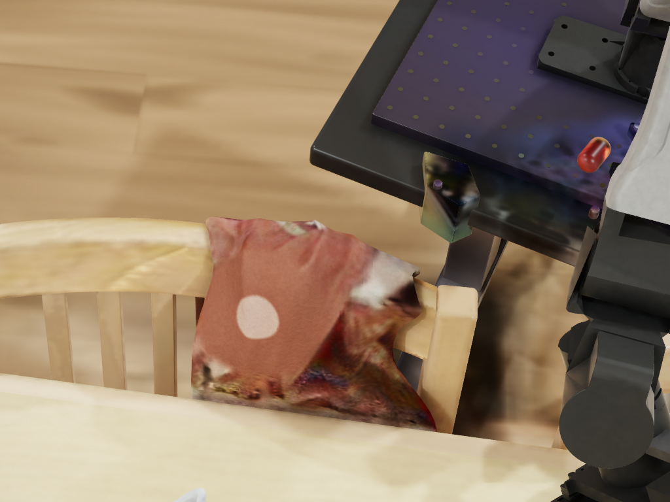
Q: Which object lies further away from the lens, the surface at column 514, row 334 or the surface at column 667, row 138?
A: My answer is the surface at column 514, row 334.
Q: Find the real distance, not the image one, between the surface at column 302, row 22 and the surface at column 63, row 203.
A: 0.6 m or so.
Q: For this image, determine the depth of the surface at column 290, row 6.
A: Approximately 2.4 m.
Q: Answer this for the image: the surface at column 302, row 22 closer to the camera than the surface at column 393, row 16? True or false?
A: false
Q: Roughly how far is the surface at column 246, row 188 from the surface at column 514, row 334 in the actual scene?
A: It's about 0.5 m.
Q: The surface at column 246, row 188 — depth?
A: Estimated at 2.2 m.
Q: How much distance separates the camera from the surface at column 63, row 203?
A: I'd estimate 2.1 m.
